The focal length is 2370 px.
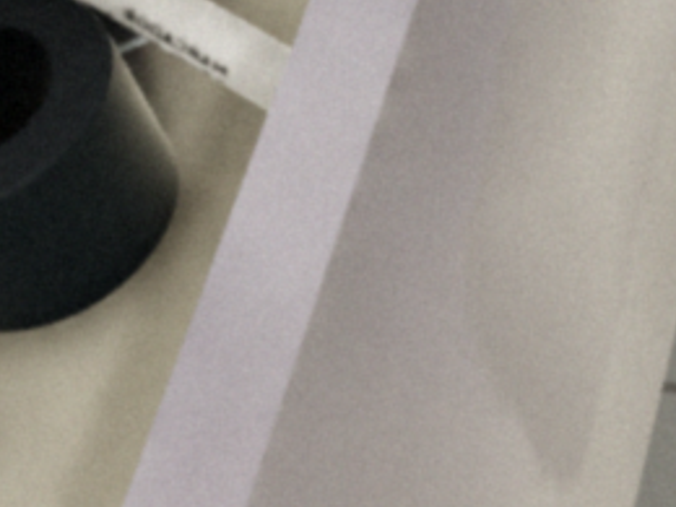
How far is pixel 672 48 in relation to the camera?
16.53 inches

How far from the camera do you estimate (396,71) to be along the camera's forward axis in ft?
0.972

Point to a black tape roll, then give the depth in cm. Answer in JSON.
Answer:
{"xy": [16, 201], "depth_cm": 40.2}

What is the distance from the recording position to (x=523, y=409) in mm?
351

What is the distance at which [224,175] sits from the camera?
1.436ft

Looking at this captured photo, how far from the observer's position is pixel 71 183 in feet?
1.334

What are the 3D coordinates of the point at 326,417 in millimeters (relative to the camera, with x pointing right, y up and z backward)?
(-1, -19, -281)

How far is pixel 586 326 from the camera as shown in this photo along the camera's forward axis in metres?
0.379

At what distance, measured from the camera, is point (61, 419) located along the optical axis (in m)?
0.413

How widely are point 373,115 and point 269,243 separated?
0.022 m

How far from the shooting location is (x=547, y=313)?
360 millimetres

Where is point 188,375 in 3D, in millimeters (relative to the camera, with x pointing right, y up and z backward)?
(-17, -14, -274)
